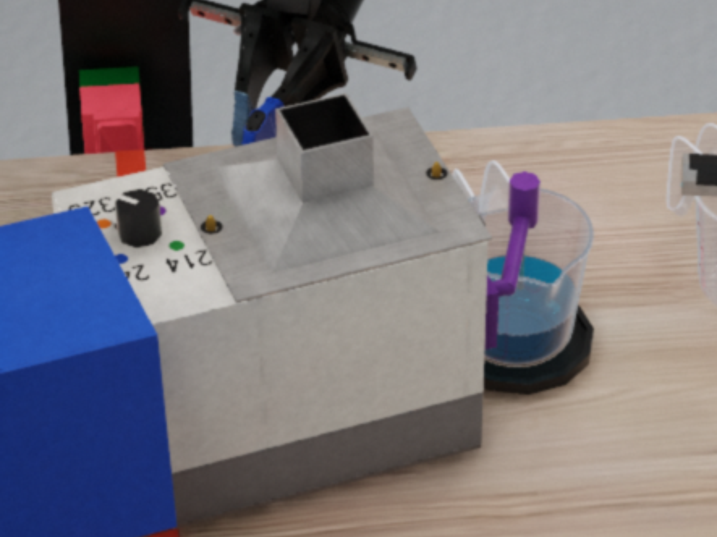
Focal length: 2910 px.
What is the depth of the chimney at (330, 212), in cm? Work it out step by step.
True size ~ 10.7 cm
Edges: (303, 103), (346, 276)
Apparent size = sqrt((346 - 303)**2 + (276 - 103)**2) = 178 px
Depth = focal length * true size / apparent size = 2910 * 10.7 / 178 = 174.9 cm
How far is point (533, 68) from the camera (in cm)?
333.8
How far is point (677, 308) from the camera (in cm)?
192.7
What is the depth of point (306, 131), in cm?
170.9
